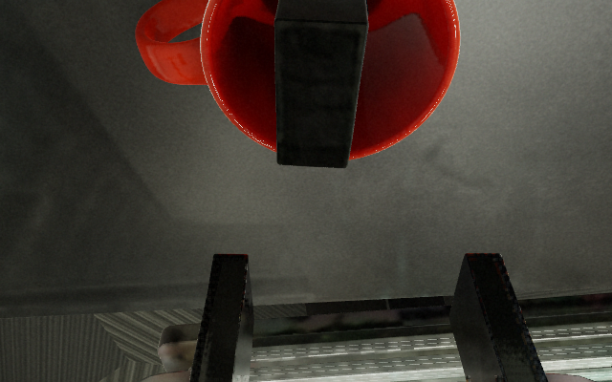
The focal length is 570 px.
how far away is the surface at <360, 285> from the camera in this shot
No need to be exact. 44 centimetres
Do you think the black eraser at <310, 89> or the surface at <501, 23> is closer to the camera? The black eraser at <310, 89>
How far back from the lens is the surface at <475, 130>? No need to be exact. 35 centimetres
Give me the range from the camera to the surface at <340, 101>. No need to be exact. 18 centimetres
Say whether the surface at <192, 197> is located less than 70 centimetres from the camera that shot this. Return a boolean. True
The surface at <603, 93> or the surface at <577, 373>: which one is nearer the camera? The surface at <603, 93>
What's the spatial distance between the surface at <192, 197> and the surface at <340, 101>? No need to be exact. 23 centimetres
